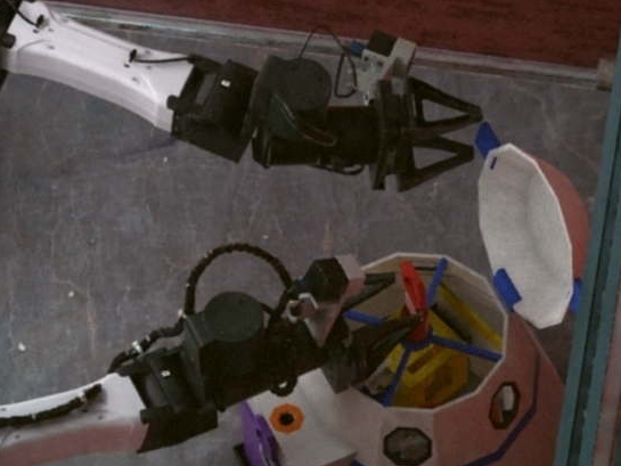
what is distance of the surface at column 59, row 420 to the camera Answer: 14.3 ft
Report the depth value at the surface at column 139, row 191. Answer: 16.1 ft
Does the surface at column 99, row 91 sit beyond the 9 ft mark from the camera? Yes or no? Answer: Yes
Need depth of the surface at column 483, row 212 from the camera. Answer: 15.0 ft
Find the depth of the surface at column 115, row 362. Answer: 14.6 ft
